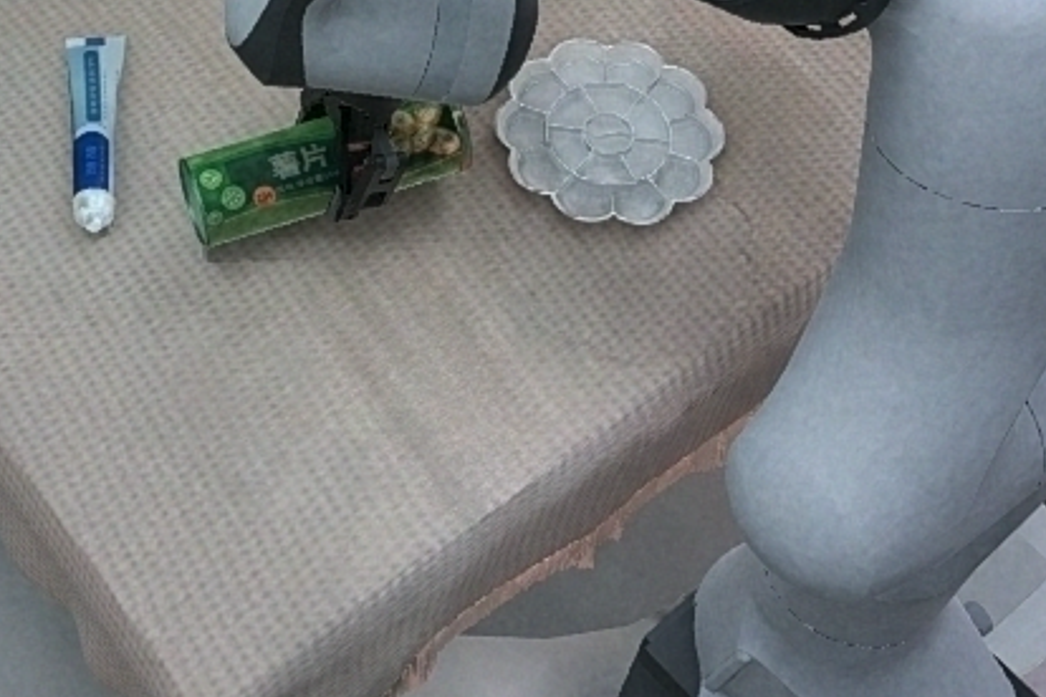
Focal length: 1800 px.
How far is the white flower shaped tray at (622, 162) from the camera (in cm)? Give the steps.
Actual span ≈ 17.9 cm
Opposite edges: (495, 125), (724, 137)
Apparent span = √((724 − 495)² + (137 − 125)²) = 229 px
Depth = focal length × actual span ÷ apparent span = 1800 × 17.9 ÷ 229 = 140.7 cm
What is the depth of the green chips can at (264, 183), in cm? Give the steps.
Actual span ≈ 6.6 cm
Opposite edges: (252, 139), (277, 227)
Apparent span = √((277 − 252)² + (227 − 139)²) = 91 px
Depth = focal length × actual span ÷ apparent span = 1800 × 6.6 ÷ 91 = 130.5 cm
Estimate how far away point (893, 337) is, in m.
0.80
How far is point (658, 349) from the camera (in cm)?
130.6
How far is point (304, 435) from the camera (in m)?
1.26
